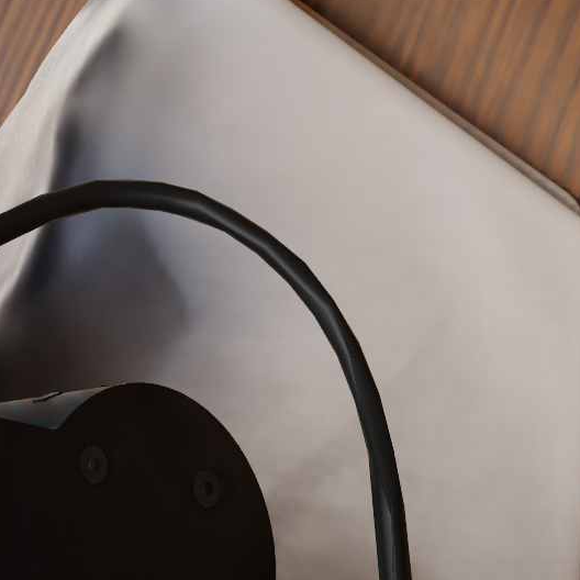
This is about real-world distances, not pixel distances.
The estimated distance from the spot at pixel x=177, y=149 to the spot at pixel x=216, y=46 is 3 cm.
Measured from the camera, the farther of the spot at pixel x=171, y=553 and the spot at pixel x=29, y=241 is the spot at pixel x=29, y=241.
From the spot at pixel x=420, y=304 to the spot at pixel x=500, y=274 it is 2 cm.
A straight line from the spot at pixel x=171, y=553 to the spot at pixel x=148, y=219 would be 23 cm long.
